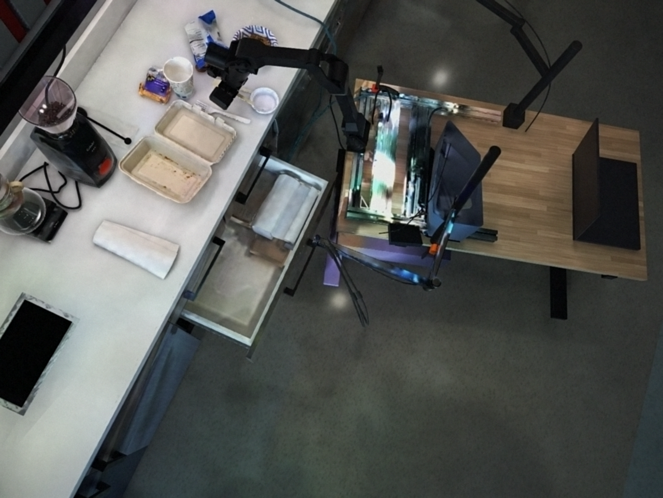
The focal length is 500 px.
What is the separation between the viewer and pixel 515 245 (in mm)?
1753

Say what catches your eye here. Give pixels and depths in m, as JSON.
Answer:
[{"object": "beige clamshell takeout container", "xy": [174, 154], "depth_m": 1.539}, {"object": "black coffee grinder", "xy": [60, 151], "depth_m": 1.318}, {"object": "black kitchen scale", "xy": [53, 210], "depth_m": 1.457}, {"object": "white folded paper towel", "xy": [145, 246], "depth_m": 1.459}]

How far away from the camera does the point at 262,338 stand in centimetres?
176.9

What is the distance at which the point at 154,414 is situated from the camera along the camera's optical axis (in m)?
1.94

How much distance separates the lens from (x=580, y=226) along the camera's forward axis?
170.2 cm

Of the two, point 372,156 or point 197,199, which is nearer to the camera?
point 197,199

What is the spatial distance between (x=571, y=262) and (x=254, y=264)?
3.821 feet

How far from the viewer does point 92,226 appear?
4.844 ft

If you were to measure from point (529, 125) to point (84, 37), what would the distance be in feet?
5.00

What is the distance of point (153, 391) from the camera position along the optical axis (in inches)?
69.40

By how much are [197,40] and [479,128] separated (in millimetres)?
1044

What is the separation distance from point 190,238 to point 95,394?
19.76 inches

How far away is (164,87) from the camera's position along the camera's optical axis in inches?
62.08

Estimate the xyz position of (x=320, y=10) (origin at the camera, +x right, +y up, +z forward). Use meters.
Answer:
(-0.039, 0.841, 1.762)

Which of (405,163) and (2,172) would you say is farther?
(405,163)

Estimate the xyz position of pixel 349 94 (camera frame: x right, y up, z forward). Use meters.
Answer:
(0.052, 0.451, 1.459)

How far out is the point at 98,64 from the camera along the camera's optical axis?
1.61 metres
